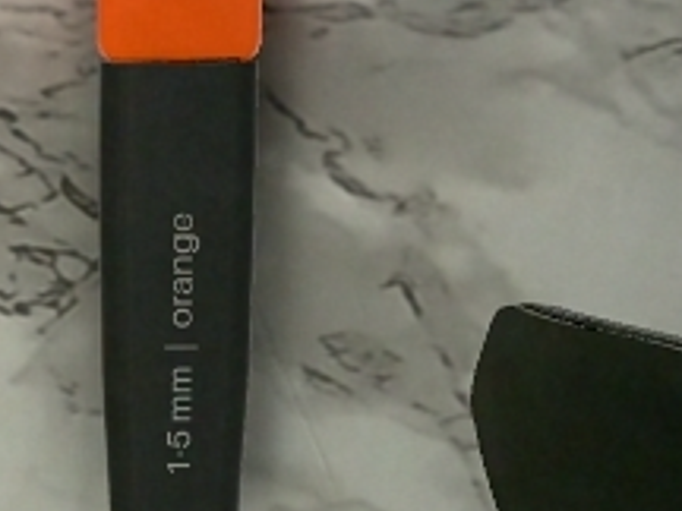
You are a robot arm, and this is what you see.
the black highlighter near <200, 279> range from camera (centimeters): 17
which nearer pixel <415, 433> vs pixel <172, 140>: pixel <172, 140>
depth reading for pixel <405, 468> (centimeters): 20
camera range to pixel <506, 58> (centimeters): 19
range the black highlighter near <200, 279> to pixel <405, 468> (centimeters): 5
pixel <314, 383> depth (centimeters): 20
